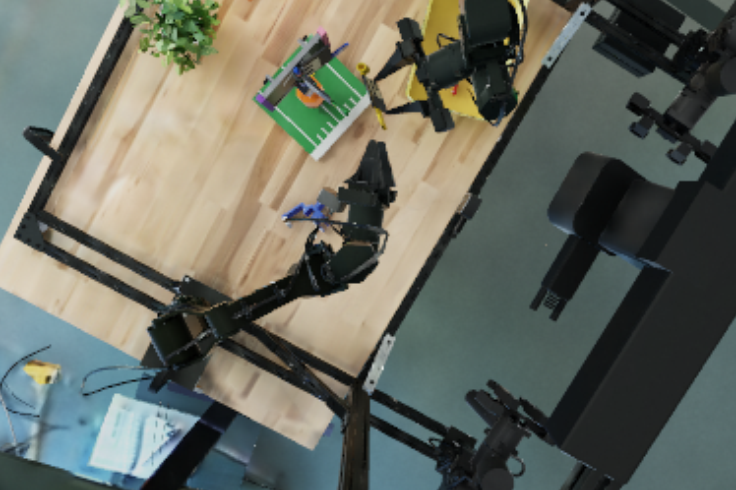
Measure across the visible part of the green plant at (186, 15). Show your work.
Real size ≈ 14.1 cm
Edge pixels: (147, 33), (218, 2)
Size in pixels = √((218 − 147)² + (33 − 2)²) = 77 px
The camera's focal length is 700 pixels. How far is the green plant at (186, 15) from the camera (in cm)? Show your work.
Distance = focal length × real size / size in pixels = 700 × 14.1 / 77 = 128.2 cm
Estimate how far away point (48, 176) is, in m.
1.36
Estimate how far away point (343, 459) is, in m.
1.06
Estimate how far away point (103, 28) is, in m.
2.08
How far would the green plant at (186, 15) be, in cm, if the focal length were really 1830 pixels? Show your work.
Distance = focal length × real size / size in pixels = 1830 × 14.1 / 77 = 335.1 cm
